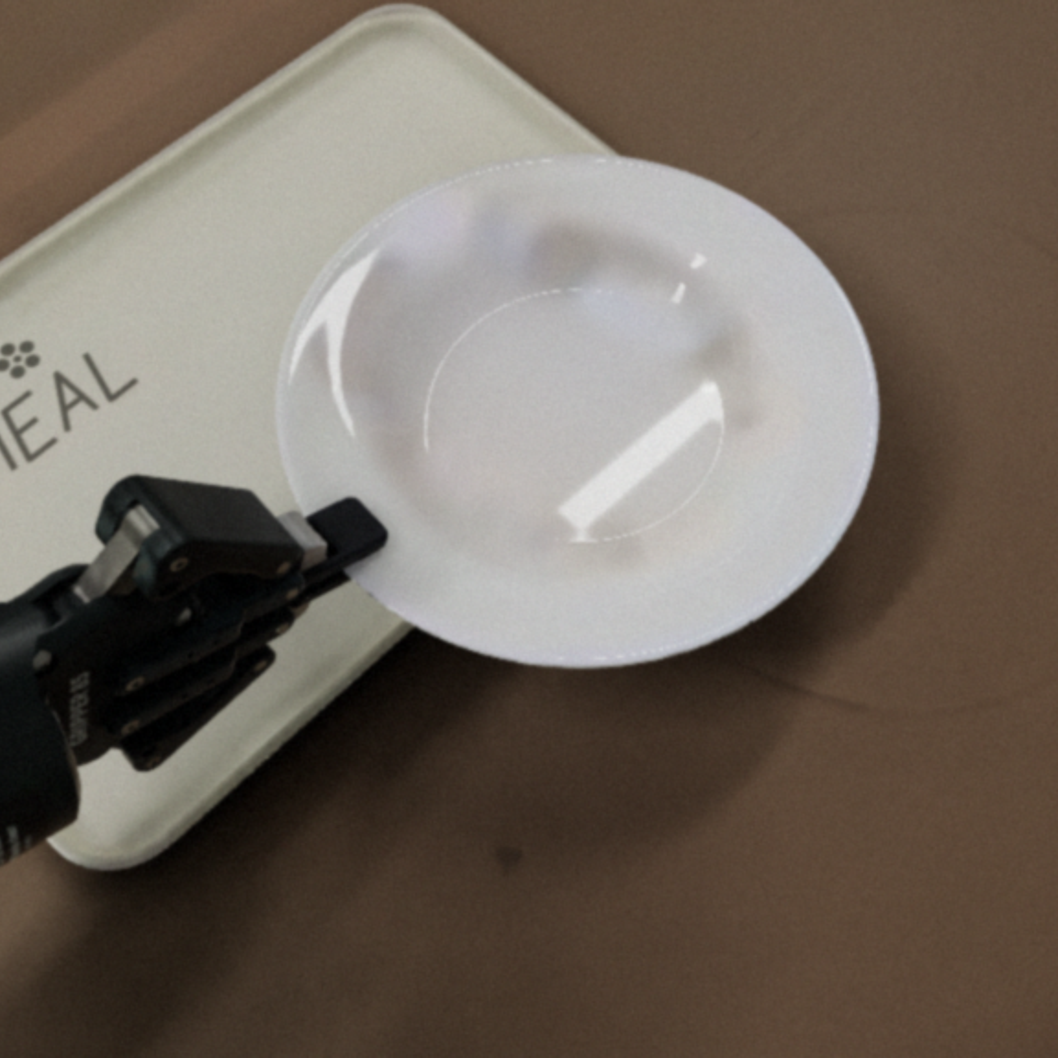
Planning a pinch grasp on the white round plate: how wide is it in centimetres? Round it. I'd estimate 22 centimeters.
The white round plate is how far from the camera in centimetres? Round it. Estimated at 45 centimeters.
